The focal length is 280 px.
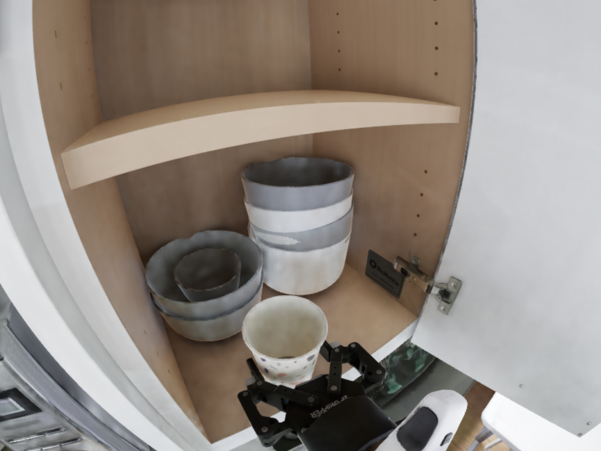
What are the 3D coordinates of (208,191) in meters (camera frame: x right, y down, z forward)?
(-0.151, -0.057, 0.440)

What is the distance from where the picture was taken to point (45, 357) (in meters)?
0.122

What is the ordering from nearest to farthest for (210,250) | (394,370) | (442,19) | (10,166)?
(10,166) < (442,19) < (210,250) < (394,370)

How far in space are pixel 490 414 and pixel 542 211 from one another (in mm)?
1111

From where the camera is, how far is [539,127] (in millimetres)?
196

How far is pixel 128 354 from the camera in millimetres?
135

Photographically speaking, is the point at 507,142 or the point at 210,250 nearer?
the point at 507,142

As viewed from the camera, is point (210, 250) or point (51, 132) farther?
point (210, 250)

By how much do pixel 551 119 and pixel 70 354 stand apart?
407mm

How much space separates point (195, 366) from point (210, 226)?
23.8 centimetres

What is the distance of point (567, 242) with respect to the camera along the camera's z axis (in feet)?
0.669

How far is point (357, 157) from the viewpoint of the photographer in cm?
43.4

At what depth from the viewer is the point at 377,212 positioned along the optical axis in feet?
1.423

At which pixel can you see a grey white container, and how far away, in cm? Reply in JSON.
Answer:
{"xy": [333, 228], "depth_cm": 39.5}

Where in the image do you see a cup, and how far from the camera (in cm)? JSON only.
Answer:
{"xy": [271, 340], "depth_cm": 32.7}

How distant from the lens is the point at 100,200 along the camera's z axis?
177 millimetres

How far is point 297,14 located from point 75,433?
61.1cm

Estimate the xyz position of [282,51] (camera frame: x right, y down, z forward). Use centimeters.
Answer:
(-2.6, -29.4, 40.6)

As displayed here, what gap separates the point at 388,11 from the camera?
0.280 metres
